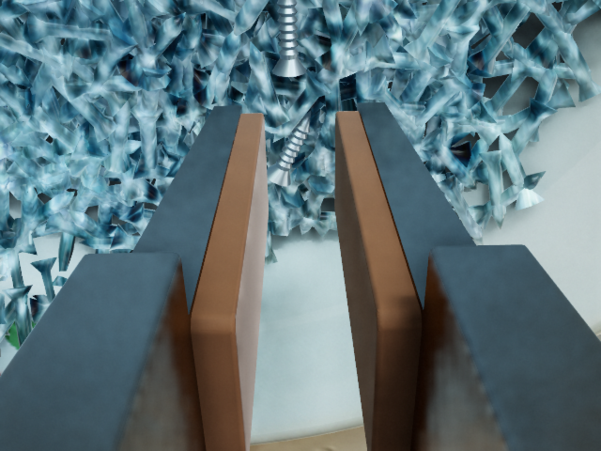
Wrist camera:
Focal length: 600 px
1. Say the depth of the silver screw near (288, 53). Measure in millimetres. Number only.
93
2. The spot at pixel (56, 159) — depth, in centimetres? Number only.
10.6
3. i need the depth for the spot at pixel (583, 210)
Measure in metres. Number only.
0.104
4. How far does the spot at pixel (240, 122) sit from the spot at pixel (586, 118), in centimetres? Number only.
5.7
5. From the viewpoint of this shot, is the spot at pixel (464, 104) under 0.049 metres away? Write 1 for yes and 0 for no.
0
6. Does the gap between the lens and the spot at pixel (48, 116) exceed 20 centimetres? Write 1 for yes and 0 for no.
0
